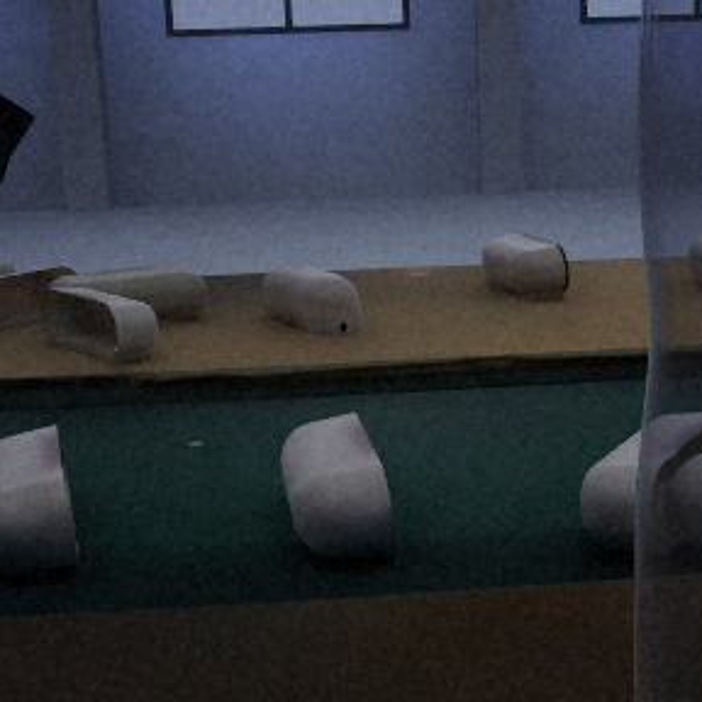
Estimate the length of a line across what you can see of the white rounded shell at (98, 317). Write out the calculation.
Physical size: about 4.4 cm
Endpoints: (89, 357), (105, 292)
Size in pixels = sqrt((105 - 89)^2 + (357 - 292)^2) = 67 px
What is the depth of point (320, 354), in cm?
77.5
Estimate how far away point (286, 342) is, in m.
0.814
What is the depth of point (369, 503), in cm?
48.6
